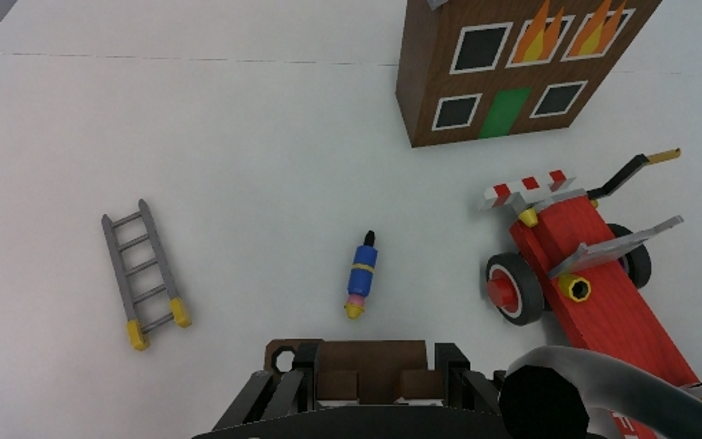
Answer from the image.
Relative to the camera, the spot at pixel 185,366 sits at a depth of 0.24 metres.
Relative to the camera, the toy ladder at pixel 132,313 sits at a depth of 0.25 metres.
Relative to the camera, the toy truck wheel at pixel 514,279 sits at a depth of 0.23 metres.
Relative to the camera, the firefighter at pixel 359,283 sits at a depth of 0.25 metres.
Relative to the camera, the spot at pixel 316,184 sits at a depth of 0.31 metres.
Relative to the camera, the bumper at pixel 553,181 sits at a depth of 0.26 metres.
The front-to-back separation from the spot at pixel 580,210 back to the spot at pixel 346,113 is 0.13 metres.
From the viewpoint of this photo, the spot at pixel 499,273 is 0.24 metres away.
